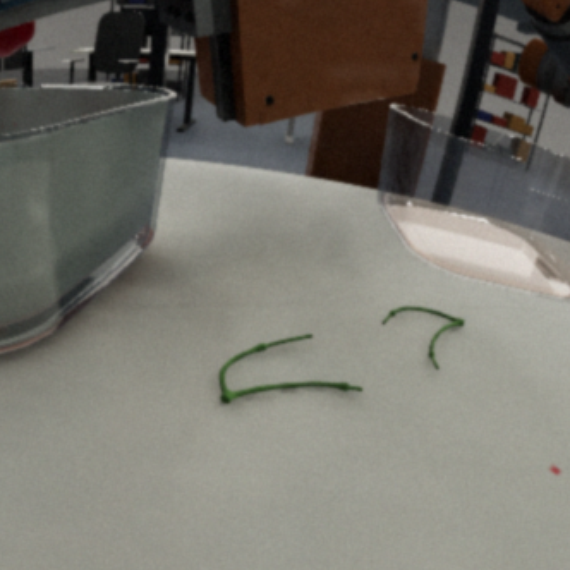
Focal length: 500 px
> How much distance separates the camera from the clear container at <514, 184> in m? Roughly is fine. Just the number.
0.23
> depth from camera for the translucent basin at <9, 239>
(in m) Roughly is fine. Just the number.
0.13
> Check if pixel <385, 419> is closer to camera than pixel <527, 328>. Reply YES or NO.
YES
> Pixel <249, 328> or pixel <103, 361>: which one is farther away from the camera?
pixel <249, 328>
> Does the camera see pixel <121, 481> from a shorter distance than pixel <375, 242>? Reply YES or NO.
YES
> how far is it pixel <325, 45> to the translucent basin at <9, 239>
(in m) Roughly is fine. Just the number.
0.13
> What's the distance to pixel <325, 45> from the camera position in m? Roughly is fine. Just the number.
0.18
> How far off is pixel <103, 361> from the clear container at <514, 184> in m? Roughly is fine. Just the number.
0.21
